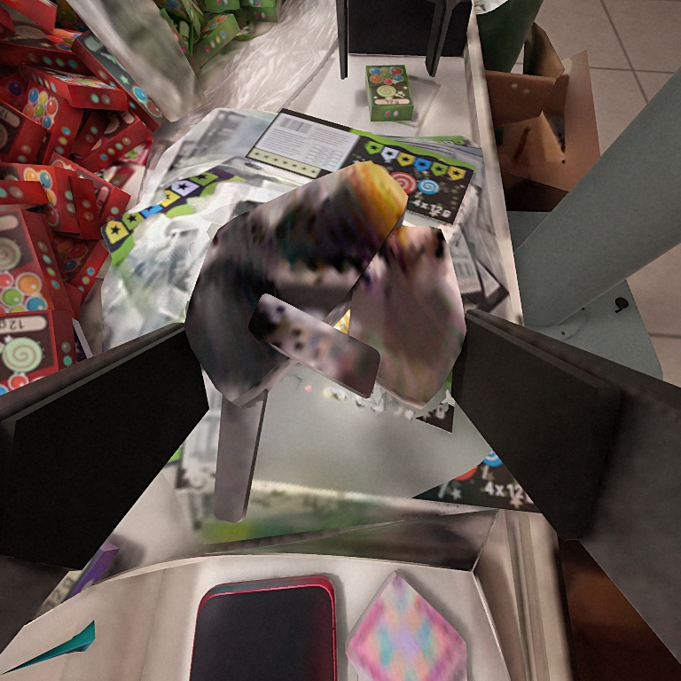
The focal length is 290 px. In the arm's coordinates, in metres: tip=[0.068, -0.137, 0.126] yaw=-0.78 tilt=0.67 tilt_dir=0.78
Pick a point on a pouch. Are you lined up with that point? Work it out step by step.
Pouch: pixel (330, 153)
Spot straight below the gripper: (337, 408)
Gap right in the picture ~ 0.003 m
Gap up in the picture ~ 0.221 m
Picture right, in the arm's axes = (cos(yaw), sin(yaw)) = (cos(-0.78), sin(-0.78)) = (0.711, -0.703)
Picture up, in the arm's axes = (-sin(yaw), cos(yaw)) = (0.703, 0.711)
Move = gap right * picture right + gap up * picture up = 0.003 * (0.711, -0.703) + 0.221 * (0.703, 0.711) = (0.157, 0.155) m
New position = tip + move = (0.068, -0.137) + (0.157, 0.155) = (0.225, 0.018) m
Length of the move = sqrt(0.157**2 + 0.155**2) = 0.221 m
Lined up (within 0.02 m)? 0.221 >= 0.02, so no
